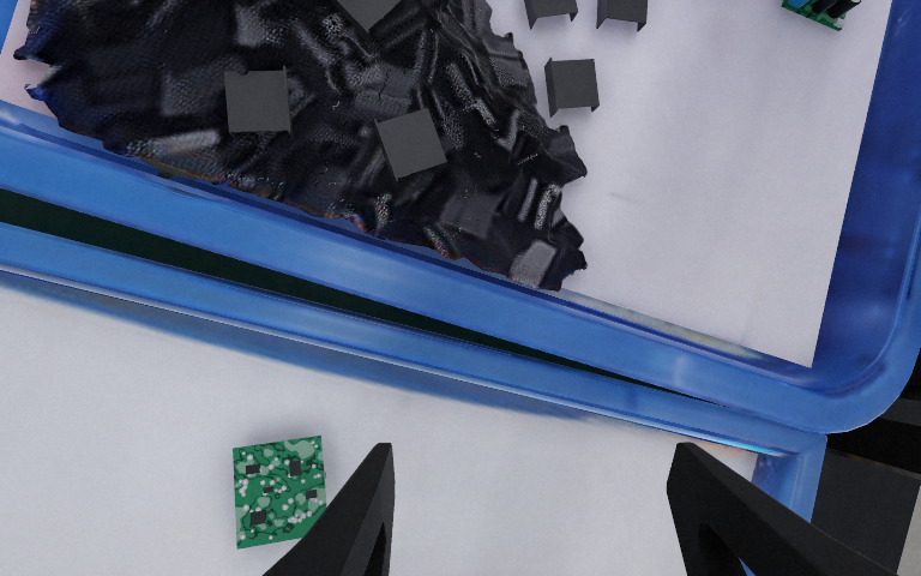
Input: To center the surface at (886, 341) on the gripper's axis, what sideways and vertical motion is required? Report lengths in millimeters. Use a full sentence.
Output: Aligning the claw with the surface at (886, 341) in gripper coordinates takes 174 millimeters right and 48 millimeters down.
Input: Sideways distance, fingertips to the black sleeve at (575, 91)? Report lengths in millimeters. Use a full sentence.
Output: Compared with the fingertips, the black sleeve at (575, 91) sits off to the side by 35 millimeters right.
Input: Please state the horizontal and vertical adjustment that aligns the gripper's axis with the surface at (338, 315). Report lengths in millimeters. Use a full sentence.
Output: The in-plane displacement from the gripper axis to the surface at (338, 315) amounts to 59 millimeters left and 15 millimeters down.
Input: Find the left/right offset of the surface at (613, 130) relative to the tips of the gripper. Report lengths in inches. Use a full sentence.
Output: Centering the tool tip on the surface at (613, 130) calls for a sideways translation of 2.2 inches right.
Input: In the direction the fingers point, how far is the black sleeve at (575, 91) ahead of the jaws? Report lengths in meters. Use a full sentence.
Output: Looking down the gripper's axis, the fingertips are behind the black sleeve at (575, 91) by 0.165 meters.
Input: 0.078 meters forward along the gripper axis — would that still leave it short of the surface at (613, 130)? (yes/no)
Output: yes
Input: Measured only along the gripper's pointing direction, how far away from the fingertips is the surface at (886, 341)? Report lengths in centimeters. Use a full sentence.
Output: The approach-axis offset between the TCP and the surface at (886, 341) is 11.6 centimeters.
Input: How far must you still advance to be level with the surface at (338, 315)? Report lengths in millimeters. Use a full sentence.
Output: The gripper's remaining advance to be level with the surface at (338, 315) is 85 millimeters.
